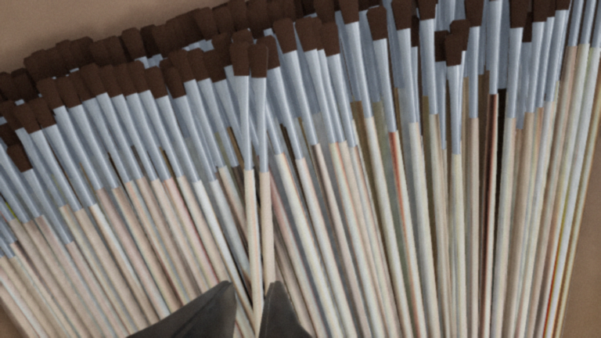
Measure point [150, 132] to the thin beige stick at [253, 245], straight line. Estimated: 5.3 centimeters.
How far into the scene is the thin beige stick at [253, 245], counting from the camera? Roughly 15.0 centimeters from the viewpoint.
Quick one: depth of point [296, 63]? Looks like 13.4 centimeters.
